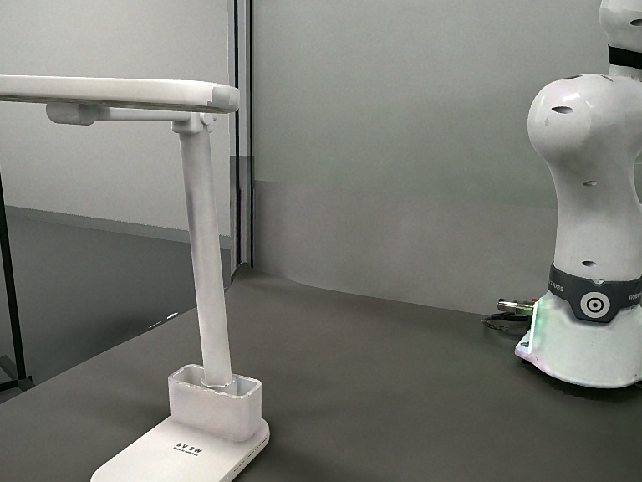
Question: Tell me the depth offset from point [551, 339] to point [451, 271]. In centimetres, please. Number only.
Answer: 29.8

Question: If you measured straight from point [551, 339] to point [451, 210] with a ruler, what would you get, in centimetres? Number only.
Answer: 33.9

Question: Tell me how far it is between the white desk lamp near [186, 443] and point [319, 420]. In centimetres, please. Number only.
Answer: 15.5

Question: If I'm looking through this camera, how far away is the white desk lamp near [186, 443], in centimetres? Number only.
Answer: 59.6

Question: What depth does the camera see point [319, 420] at, in centimetres? Number only.
Answer: 66.4

Question: Let me check the distance from point [451, 271] to point [525, 382]. In centimetres, please. Number only.
Answer: 30.9

Question: Let me know the depth of point [366, 131]. In centimetres, please. Number only.
Answer: 103.8

